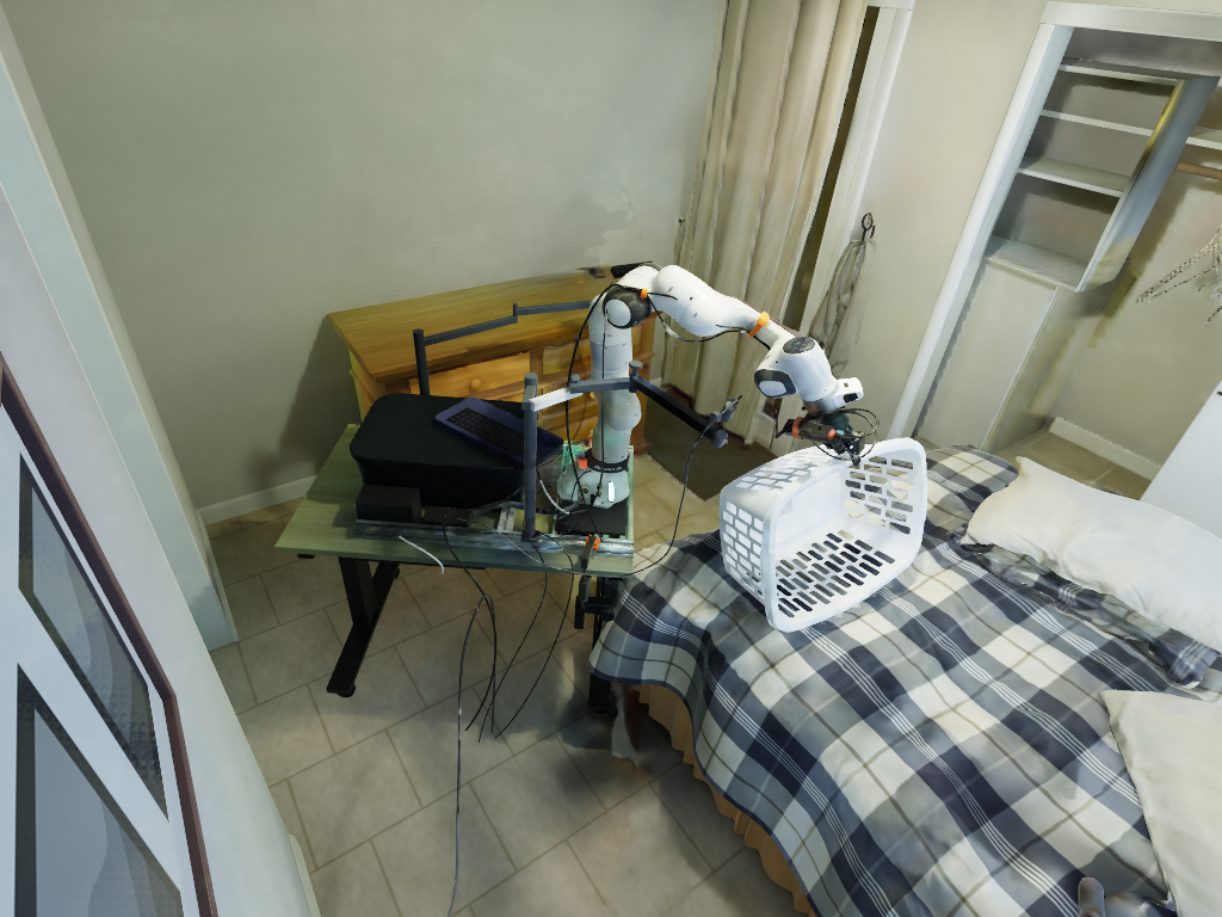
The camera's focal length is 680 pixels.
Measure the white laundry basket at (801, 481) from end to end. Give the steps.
Actual span ≈ 59.2 cm
Opposite edges: (726, 570), (927, 485)
Span in the image = √((927 - 726)² + (570 - 485)²) = 218 px
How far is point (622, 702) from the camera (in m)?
2.360
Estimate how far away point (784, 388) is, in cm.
154.8
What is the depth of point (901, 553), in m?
1.914
